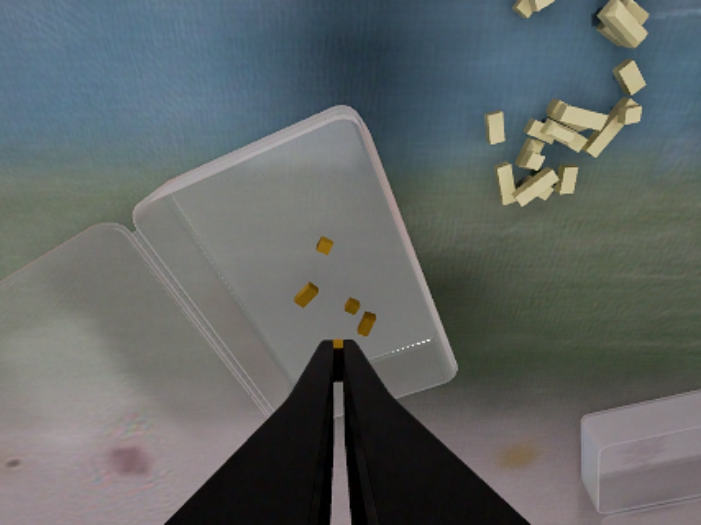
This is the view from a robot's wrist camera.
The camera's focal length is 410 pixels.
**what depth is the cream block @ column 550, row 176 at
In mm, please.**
118 millimetres

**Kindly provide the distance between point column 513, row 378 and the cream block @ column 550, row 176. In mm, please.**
89 millimetres

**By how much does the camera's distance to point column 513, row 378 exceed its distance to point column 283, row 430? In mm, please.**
104 millimetres

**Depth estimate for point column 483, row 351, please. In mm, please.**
161 millimetres

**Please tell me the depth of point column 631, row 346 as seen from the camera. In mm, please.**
164 millimetres

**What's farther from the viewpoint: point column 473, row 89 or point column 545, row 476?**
point column 545, row 476

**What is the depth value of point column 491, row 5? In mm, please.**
103 millimetres

